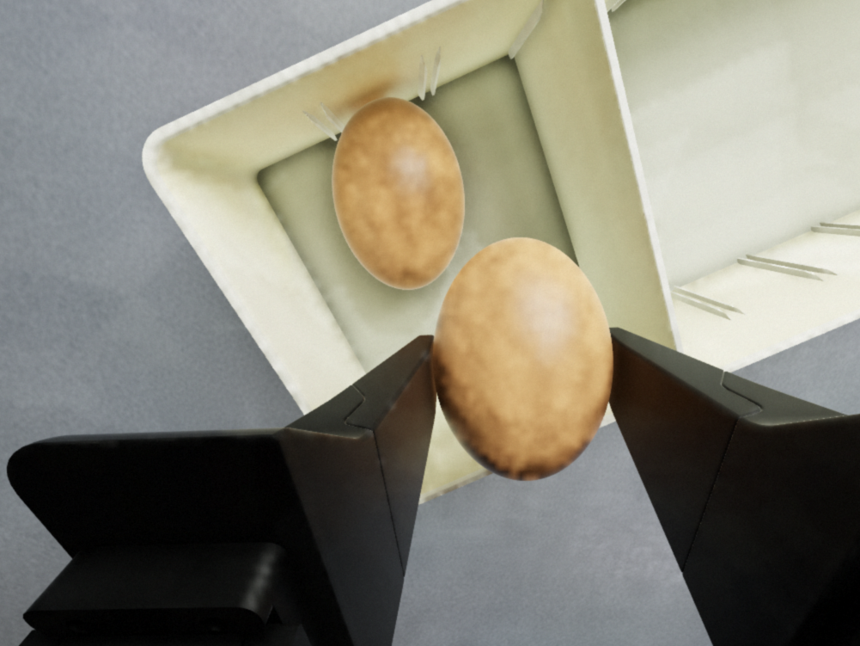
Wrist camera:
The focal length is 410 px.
The brown egg located at (548, 320) is at a depth of 82mm.
The real width of the brown egg located at (548, 320) is roughly 40mm.
